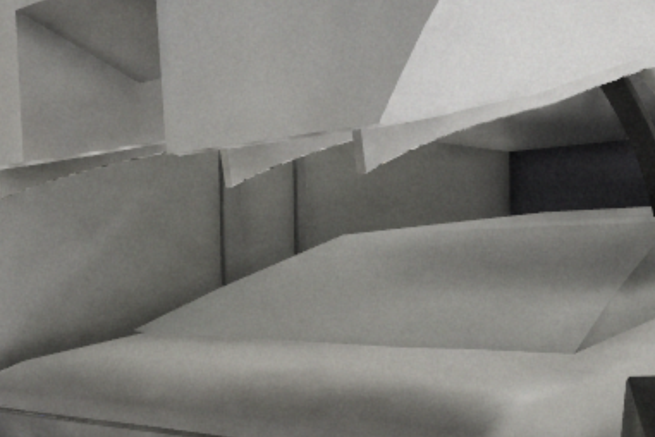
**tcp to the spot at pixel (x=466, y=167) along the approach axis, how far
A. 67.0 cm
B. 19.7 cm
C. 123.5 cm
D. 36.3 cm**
D

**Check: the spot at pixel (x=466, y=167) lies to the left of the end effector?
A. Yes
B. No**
A

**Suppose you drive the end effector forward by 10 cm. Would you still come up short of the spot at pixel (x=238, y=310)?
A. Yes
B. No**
A

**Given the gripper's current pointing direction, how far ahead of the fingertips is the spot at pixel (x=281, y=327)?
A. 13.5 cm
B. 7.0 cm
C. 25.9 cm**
A

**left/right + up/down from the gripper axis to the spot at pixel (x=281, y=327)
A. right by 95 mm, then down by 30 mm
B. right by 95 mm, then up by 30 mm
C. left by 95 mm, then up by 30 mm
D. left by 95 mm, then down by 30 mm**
D

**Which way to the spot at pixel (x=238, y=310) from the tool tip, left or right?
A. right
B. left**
B

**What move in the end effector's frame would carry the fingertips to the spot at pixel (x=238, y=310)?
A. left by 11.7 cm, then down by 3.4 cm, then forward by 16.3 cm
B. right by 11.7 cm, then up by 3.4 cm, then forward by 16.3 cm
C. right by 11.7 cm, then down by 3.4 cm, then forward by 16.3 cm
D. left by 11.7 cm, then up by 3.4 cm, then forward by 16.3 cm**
A

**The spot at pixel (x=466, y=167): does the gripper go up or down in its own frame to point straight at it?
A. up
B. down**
B

